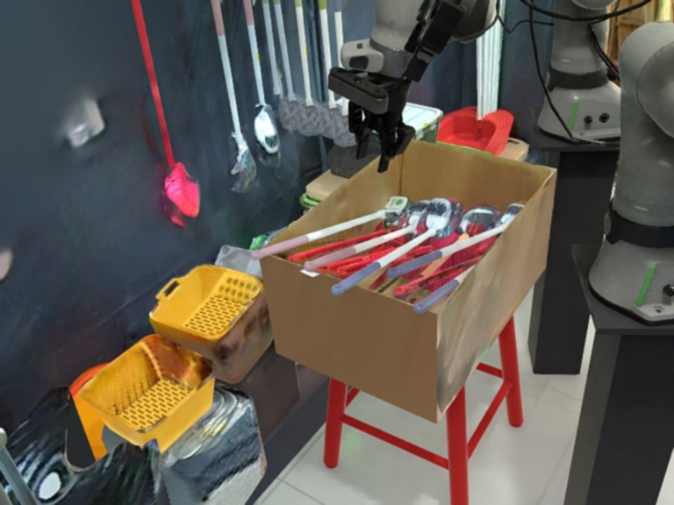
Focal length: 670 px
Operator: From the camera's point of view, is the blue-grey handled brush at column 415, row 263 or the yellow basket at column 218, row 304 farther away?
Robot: yellow basket
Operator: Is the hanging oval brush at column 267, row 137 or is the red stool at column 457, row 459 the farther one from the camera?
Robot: hanging oval brush
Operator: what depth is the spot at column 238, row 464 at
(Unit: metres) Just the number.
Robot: 1.45
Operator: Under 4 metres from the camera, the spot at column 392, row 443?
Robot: Yes
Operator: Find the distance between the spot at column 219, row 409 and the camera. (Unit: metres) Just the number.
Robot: 1.45
